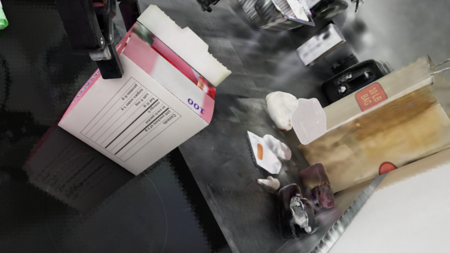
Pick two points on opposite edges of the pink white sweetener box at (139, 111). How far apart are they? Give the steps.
Actual size: about 19.0 cm
Edges: (105, 155), (199, 38)
Apparent size = sqrt((199 - 105)^2 + (155 - 38)^2) = 150 px
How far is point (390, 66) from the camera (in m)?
1.287
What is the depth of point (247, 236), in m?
0.592
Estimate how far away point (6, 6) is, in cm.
47.5
